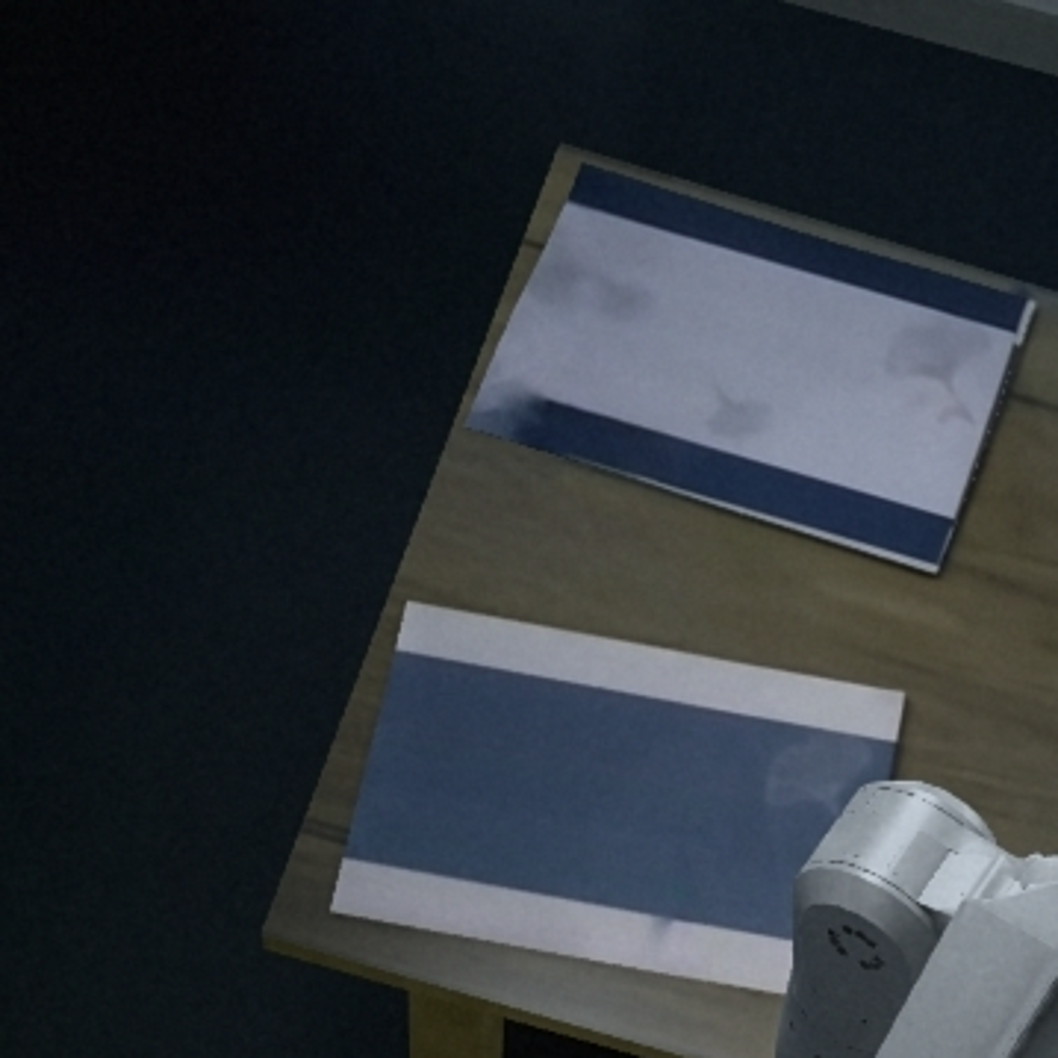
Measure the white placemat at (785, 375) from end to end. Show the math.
Real size ≈ 42.8 cm
Opposite edges: (521, 293), (986, 438)
Apparent size = sqrt((986 - 521)^2 + (438 - 293)^2) = 487 px
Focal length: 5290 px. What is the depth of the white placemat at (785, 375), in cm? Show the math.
Distance = focal length * real size / apparent size = 5290 * 42.8 / 487 = 464.9 cm
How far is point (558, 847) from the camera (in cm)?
440.2
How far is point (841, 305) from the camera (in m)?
4.666
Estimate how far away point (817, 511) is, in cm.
456.9
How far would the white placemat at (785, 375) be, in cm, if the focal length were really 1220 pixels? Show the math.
Distance = focal length * real size / apparent size = 1220 * 42.8 / 487 = 107.2 cm
